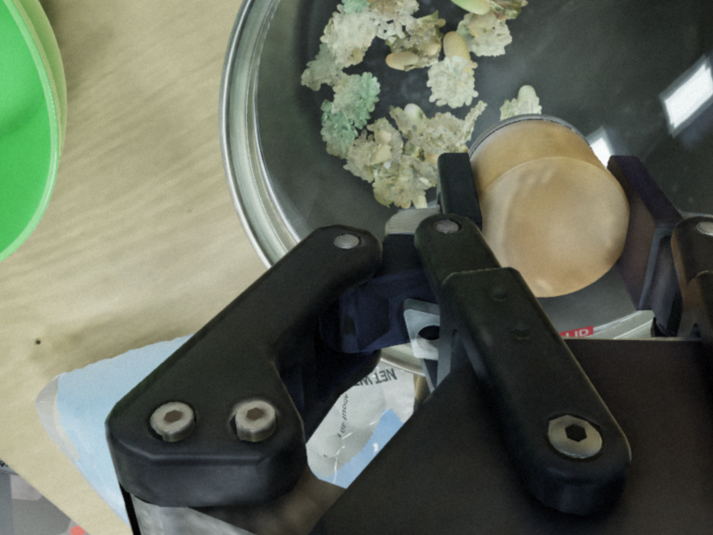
Check whether the distance from the camera to pixel (572, 357) is below 40 mm. True or false? Answer: False.
Pixel (111, 495) is less than 200 mm from camera, true? True or false? Answer: False.
Judging by depth only, is pixel (99, 515) nearer to the viewer than pixel (53, 94)? True or false? Answer: False.
